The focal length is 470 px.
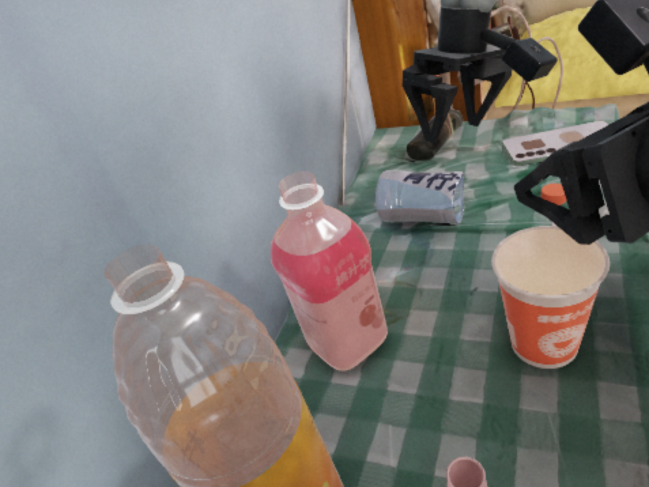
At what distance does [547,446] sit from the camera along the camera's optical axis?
0.373 m

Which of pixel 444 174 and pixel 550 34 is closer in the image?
pixel 444 174

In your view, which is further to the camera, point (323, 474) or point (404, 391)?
point (404, 391)

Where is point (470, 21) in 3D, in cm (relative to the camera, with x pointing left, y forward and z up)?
(-15.9, 50.7, 24.2)

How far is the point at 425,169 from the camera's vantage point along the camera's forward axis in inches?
29.78

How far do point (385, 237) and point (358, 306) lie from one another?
0.220 metres

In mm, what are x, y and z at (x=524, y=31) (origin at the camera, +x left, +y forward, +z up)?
(-514, 1184, 542)

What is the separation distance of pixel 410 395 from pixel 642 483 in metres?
0.190

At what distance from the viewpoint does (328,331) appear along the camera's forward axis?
0.440m

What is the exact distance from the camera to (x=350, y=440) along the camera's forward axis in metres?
0.424

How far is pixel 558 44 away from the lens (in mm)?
1057

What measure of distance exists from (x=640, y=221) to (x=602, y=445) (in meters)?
0.193

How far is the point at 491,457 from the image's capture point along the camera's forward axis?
37.7 cm

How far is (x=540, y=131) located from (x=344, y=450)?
0.619 metres

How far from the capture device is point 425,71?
0.546 metres

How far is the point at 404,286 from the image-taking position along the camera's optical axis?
1.846 feet

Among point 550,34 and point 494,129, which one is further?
point 550,34
